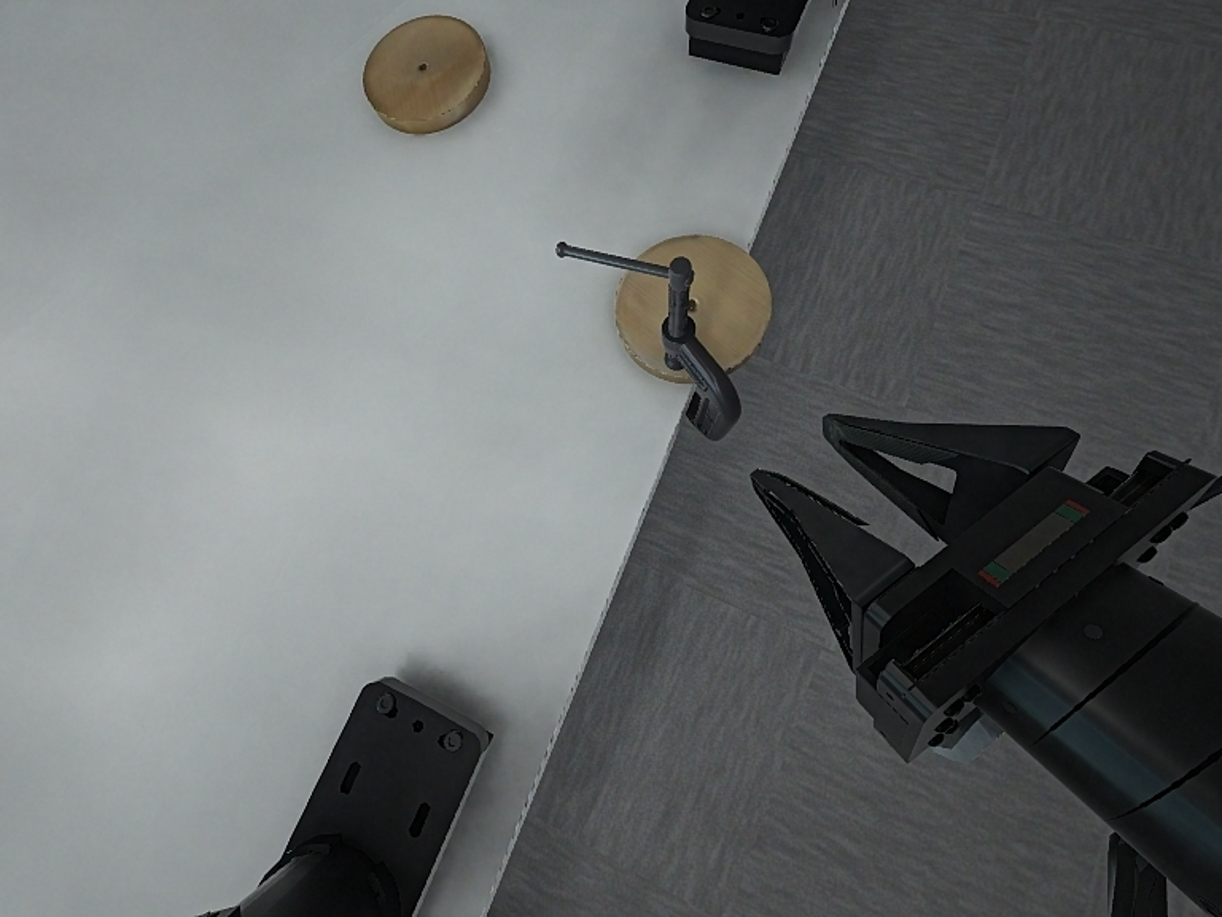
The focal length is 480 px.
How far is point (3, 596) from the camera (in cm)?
30.8
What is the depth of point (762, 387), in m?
1.012
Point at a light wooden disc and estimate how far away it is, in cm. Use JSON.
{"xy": [438, 83], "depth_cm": 33.5}
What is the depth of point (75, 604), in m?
0.301
